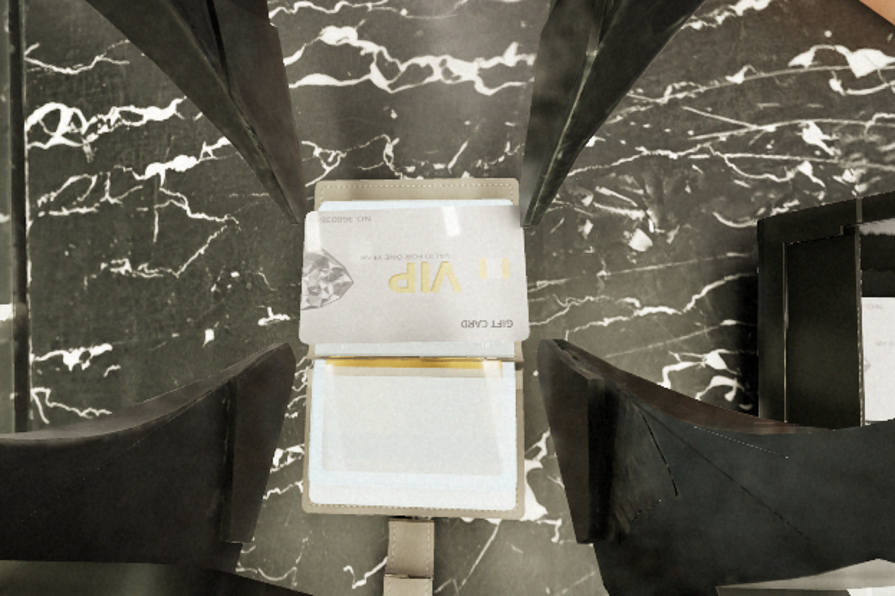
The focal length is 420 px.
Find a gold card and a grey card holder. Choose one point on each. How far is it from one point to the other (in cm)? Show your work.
Gold card: at (407, 364), depth ≈ 20.0 cm
Grey card holder: at (358, 464), depth ≈ 19.4 cm
Difference across the image ≈ 5.2 cm
Depth difference = 20.0 - 19.4 = 0.6 cm
Distance = sqrt(difference across the image^2 + depth difference^2) = sqrt(5.2^2 + 0.6^2) = 5.2 cm
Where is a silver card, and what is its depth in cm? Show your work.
Location: (423, 286)
Opposite edges: (303, 275), (525, 272)
Span in the image = sqrt((525 - 303)^2 + (275 - 272)^2) = 222 px
Physical span ≈ 8.5 cm
Distance = focal length * physical span / span in the image = 420 * 8.5 / 222 = 16.1 cm
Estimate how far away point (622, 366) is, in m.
0.200
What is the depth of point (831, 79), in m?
0.211
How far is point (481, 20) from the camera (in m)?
0.228
